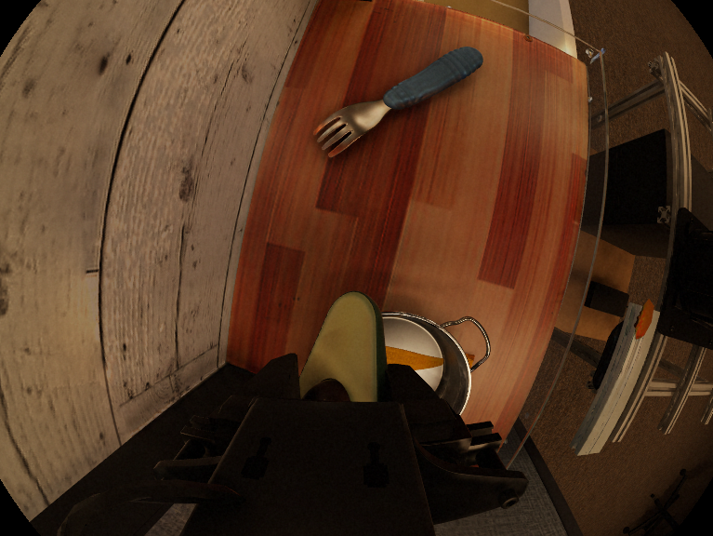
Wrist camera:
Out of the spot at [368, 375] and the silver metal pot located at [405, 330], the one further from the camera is the silver metal pot located at [405, 330].
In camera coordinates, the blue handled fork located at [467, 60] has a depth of 148 millimeters.
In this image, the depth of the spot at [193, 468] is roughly 49 millimeters.
